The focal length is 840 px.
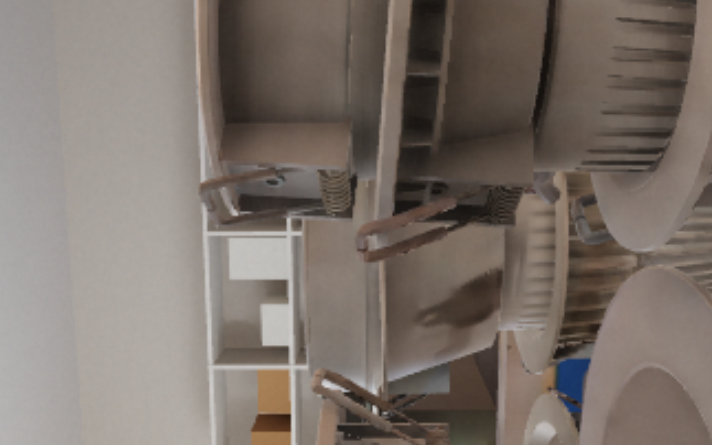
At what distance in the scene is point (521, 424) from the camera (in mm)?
665

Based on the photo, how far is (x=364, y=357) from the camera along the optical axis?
14.97 inches

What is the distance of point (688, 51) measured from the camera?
0.553 feet

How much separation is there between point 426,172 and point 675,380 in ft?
0.30

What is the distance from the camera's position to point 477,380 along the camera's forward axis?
110.8 cm

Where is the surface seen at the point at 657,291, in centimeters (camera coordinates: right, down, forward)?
(7.8, 1.8, 21.9)

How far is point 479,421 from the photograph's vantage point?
98.3 cm

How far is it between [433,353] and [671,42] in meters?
0.24

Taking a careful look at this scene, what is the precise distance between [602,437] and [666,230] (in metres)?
0.12

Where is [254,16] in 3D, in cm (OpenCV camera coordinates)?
(-1.9, -3.9, 16.5)

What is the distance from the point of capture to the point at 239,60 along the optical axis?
167 mm

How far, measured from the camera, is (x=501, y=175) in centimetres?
16.9

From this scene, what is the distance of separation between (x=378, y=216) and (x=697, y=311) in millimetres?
80

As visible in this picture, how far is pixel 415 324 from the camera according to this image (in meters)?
0.37

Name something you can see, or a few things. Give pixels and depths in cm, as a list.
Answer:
- white round downlight (589, 16): 16.8 cm
